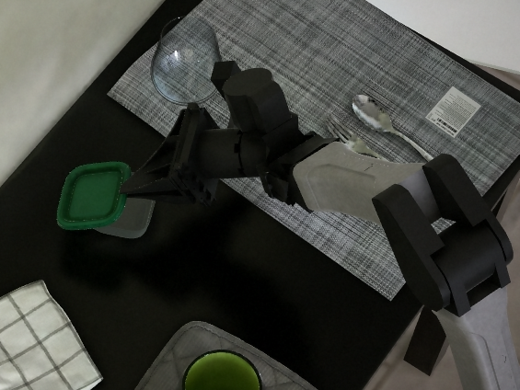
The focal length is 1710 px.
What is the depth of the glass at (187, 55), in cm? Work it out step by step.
True span ≈ 11.0 cm
Opposite edges: (179, 104), (195, 16)
Span in pixels = √((195 - 179)² + (104 - 16)²) = 89 px
Distance from the camera = focal length × true span / span in pixels = 1710 × 11.0 / 89 = 211.3 cm
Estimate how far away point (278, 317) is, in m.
2.012
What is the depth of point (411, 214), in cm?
162.6
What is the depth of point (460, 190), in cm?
164.2
